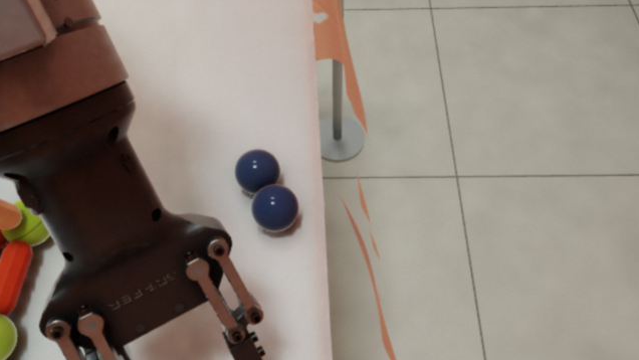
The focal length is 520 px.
| estimated depth of the blue ball at (265, 207) | 0.364 m |
| pixel (77, 256) vs pixel (302, 354) farther | pixel (302, 354) |
| distance from camera to pixel (350, 262) | 1.165 m |
| depth to pixel (377, 284) | 1.138 m |
| est. distance pixel (385, 196) to pixel (406, 285) | 0.223 m |
